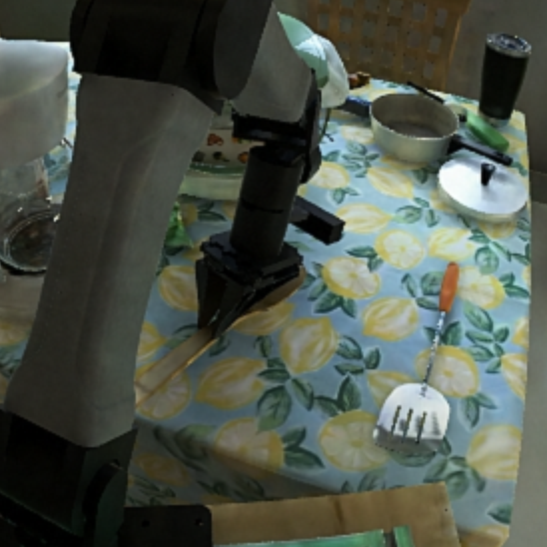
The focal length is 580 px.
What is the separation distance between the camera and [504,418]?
0.614 metres

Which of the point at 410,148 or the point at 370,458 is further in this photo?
the point at 410,148

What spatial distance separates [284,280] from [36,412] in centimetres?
38.6

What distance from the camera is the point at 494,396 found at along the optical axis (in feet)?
2.082

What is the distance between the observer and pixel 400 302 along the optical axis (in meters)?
0.735

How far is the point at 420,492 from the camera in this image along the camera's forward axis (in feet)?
1.597

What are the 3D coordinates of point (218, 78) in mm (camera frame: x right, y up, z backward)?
(-26, 100, -285)

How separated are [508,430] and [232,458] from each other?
308 millimetres

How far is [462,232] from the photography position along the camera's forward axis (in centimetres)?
83.7

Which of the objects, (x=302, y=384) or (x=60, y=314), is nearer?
(x=60, y=314)

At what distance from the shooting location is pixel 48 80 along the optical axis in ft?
1.713

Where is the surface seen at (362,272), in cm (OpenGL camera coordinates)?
(11.9, 0.1, -77.1)

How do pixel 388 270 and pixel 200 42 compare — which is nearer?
pixel 200 42

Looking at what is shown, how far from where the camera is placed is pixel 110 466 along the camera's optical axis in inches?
12.26

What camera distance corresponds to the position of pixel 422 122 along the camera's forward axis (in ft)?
3.420

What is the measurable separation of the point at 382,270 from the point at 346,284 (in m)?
0.058

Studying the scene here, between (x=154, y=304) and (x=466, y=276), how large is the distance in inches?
16.53
